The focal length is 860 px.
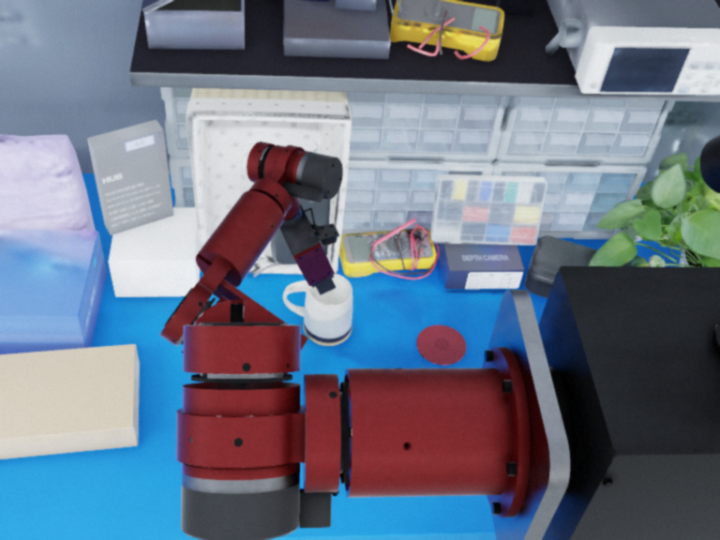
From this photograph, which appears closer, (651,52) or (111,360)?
(651,52)

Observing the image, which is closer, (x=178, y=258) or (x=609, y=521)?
(x=609, y=521)

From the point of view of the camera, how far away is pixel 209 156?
1455 millimetres

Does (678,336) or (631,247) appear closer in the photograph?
(678,336)

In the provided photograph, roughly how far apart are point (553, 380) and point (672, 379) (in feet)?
0.328

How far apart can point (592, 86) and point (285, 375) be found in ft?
2.347

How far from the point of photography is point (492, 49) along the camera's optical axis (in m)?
1.256

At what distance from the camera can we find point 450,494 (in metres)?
0.709

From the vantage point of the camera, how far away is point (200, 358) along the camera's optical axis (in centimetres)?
68.0

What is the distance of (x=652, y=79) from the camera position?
1.208 meters

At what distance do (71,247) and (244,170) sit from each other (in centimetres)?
31.8

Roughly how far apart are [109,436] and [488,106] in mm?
808

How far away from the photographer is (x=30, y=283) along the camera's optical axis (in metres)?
1.375

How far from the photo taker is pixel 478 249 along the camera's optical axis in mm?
1581

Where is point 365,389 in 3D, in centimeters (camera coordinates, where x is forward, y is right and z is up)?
(69.1, 0.4, -9.6)

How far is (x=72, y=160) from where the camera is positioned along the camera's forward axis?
1.414m

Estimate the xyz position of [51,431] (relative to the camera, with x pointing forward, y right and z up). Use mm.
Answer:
(1253, -452, -236)
